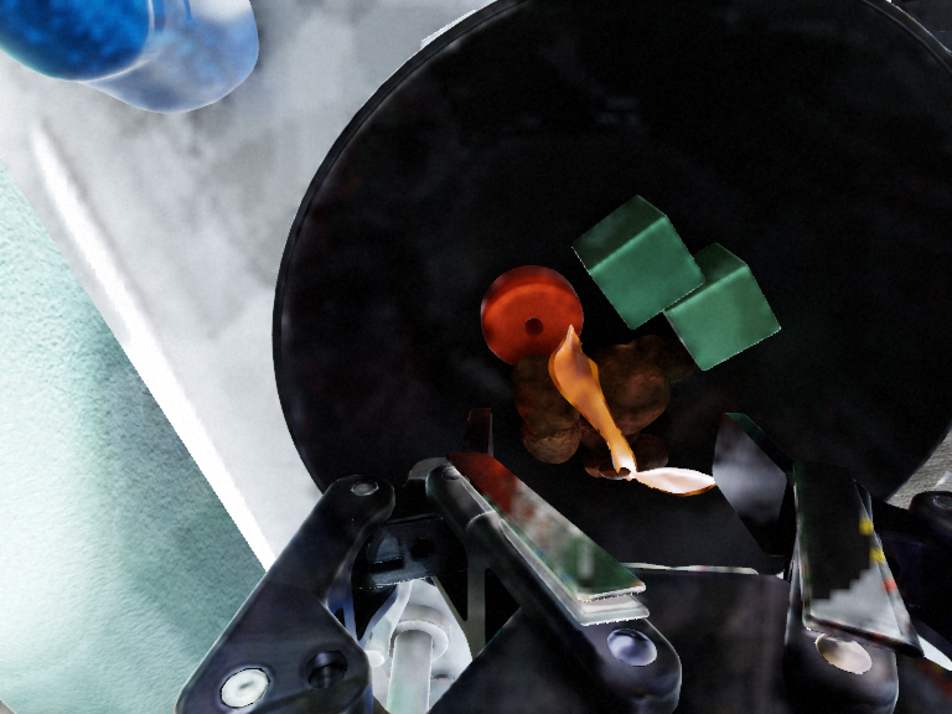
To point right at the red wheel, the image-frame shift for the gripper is up.
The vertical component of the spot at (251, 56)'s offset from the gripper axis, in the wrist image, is 4 in up.
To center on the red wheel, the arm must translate left.
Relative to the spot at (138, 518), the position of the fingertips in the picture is higher.
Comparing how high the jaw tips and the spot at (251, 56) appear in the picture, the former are lower.
